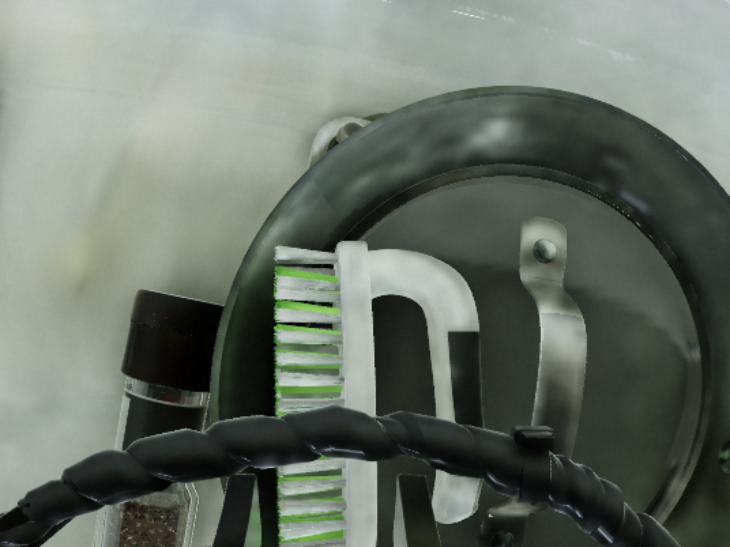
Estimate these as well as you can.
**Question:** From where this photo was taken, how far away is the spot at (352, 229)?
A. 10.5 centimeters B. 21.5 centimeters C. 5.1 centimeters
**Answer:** B.

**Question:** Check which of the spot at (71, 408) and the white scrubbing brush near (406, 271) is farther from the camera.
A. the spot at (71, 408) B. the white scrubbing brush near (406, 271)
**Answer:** A.

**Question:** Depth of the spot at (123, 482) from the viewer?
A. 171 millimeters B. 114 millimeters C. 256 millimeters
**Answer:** B.

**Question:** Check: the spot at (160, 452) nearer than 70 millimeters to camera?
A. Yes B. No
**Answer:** B.

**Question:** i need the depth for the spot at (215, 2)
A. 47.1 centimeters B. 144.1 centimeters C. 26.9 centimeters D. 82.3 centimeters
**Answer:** C.

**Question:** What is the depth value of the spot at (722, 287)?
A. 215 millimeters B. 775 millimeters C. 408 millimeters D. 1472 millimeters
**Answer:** A.

